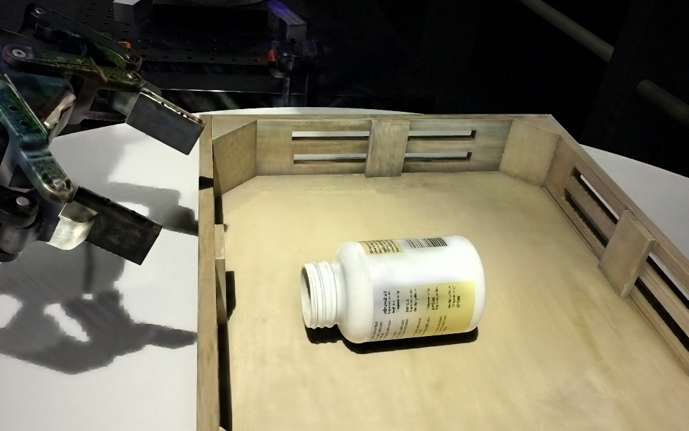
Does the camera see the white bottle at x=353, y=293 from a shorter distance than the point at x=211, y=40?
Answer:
Yes
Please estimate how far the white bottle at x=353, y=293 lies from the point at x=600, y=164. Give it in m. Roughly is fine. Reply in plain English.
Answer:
Best guess: 0.33 meters.
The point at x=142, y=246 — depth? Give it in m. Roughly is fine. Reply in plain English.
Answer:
0.26 meters or so.
